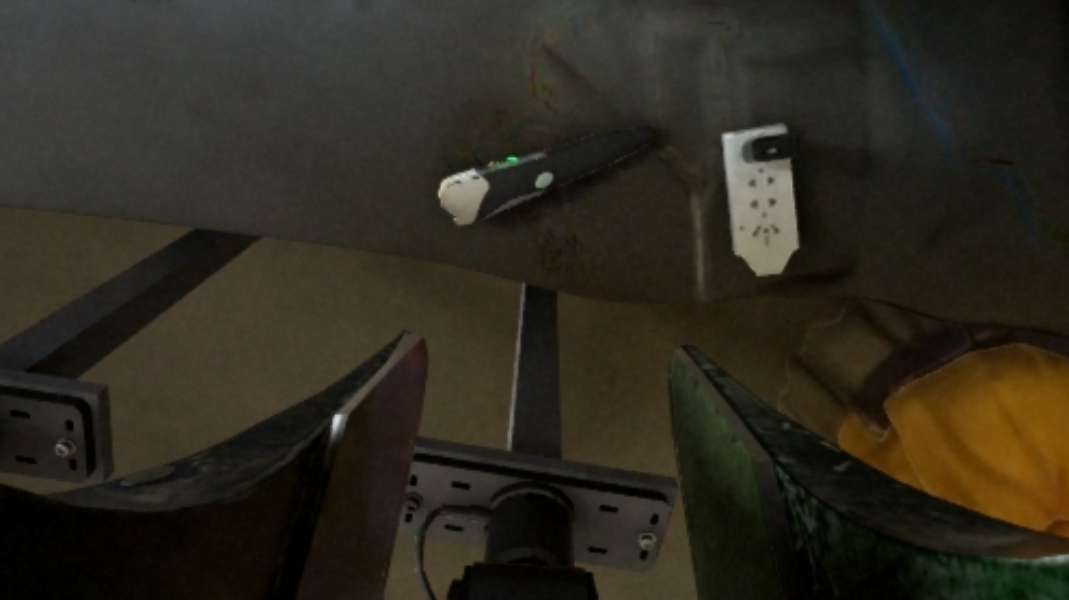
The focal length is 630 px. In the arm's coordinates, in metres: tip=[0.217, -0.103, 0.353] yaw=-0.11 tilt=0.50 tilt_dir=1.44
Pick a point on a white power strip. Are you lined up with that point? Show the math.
White power strip: pixel (772, 234)
Where the gripper would land: (545, 107)
Gap right in the image ≈ 0.185 m
Gap up in the image ≈ -0.093 m
Image right, in the arm's axes = (cos(yaw), sin(yaw)) = (cos(-0.11), sin(-0.11)) = (0.994, -0.110)
Image up, in the arm's axes = (-sin(yaw), cos(yaw)) = (0.110, 0.994)
Move = gap right * image right + gap up * image up = 0.185 * (0.994, -0.110) + (-0.093) * (0.110, 0.994) = (0.174, -0.113) m
New position = tip + move = (0.217, -0.103) + (0.174, -0.113) = (0.391, -0.216) m
Distance to move = sqrt(0.174^2 + (-0.113)^2) = 0.207 m
Lined up (within 0.02 m)? 0.207 >= 0.02, so no
